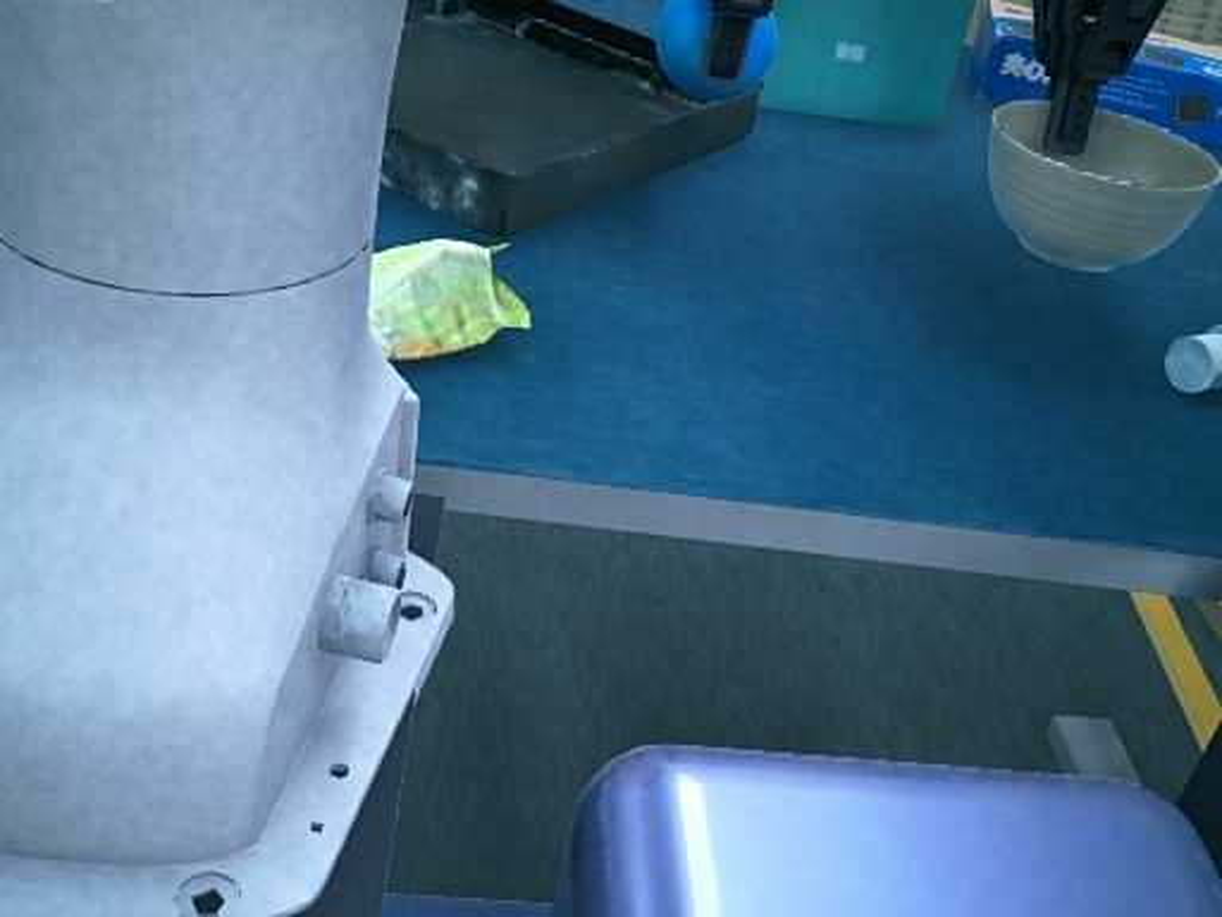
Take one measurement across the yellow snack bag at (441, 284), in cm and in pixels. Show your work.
True span: about 5.1 cm
Edges: (433, 241), (455, 351)
Span in the image = sqrt((455 - 433)^2 + (351 - 241)^2) = 112 px
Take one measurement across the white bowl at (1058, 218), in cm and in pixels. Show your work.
True span: about 10.5 cm
Edges: (988, 174), (1202, 206)
Span in the image = sqrt((1202 - 988)^2 + (206 - 174)^2) = 216 px
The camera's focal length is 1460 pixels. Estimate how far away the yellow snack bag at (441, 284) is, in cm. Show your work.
Distance from the camera = focal length * true span / span in the image = 1460 * 5.1 / 112 = 66.5 cm
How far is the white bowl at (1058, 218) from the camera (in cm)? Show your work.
Distance from the camera = focal length * true span / span in the image = 1460 * 10.5 / 216 = 71.0 cm
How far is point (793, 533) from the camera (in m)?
0.64
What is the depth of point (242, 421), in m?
0.40
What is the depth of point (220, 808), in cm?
38.6
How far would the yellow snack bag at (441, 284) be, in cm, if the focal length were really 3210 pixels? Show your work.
Distance from the camera = focal length * true span / span in the image = 3210 * 5.1 / 112 = 146.2 cm
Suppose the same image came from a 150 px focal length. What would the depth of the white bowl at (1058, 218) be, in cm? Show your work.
Distance from the camera = focal length * true span / span in the image = 150 * 10.5 / 216 = 7.3 cm
